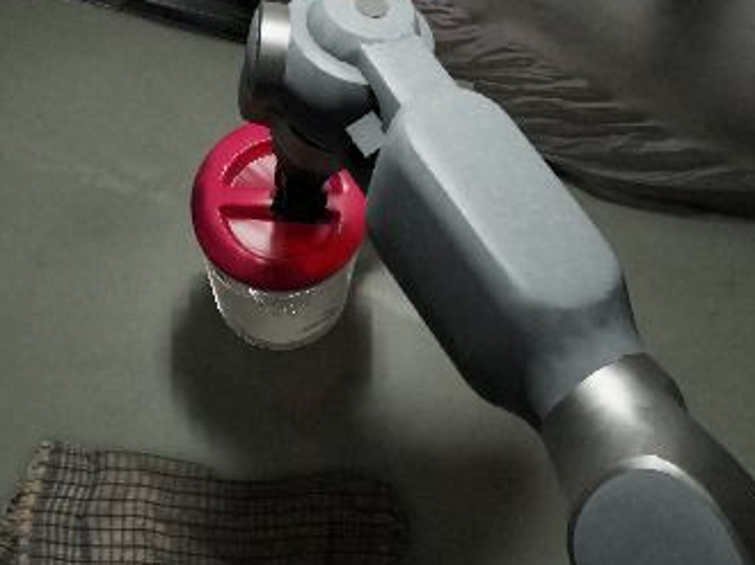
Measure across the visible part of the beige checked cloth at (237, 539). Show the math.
Actual size ≈ 35.3 cm
Edges: (2, 514), (406, 557)
Size in pixels = √((406 − 2)² + (557 − 514)²) = 406 px
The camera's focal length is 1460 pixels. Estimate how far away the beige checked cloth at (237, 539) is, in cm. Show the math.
Depth = focal length × actual size ÷ size in pixels = 1460 × 35.3 ÷ 406 = 126.9 cm
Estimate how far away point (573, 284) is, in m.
0.724
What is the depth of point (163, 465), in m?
1.298
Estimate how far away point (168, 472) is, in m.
1.297
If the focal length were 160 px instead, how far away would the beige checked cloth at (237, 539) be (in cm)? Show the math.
Depth = focal length × actual size ÷ size in pixels = 160 × 35.3 ÷ 406 = 13.9 cm
